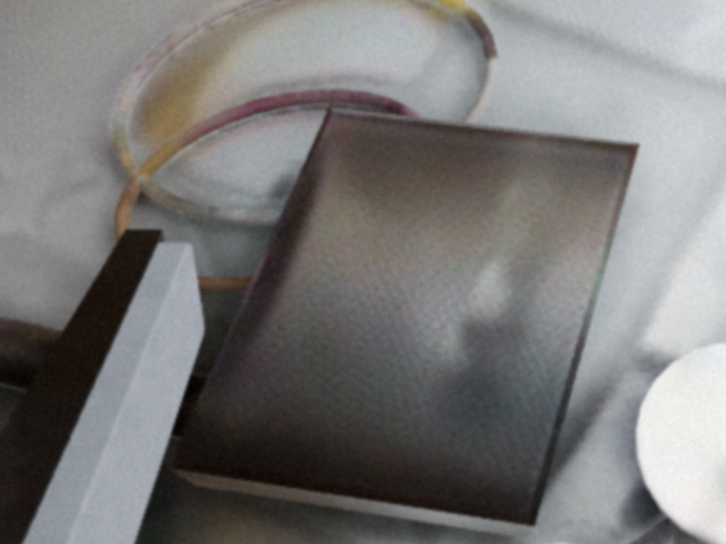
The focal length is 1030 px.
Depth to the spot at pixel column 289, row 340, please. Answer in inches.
4.2
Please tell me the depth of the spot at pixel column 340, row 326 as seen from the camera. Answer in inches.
4.2
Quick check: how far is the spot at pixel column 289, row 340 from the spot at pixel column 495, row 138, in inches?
1.3
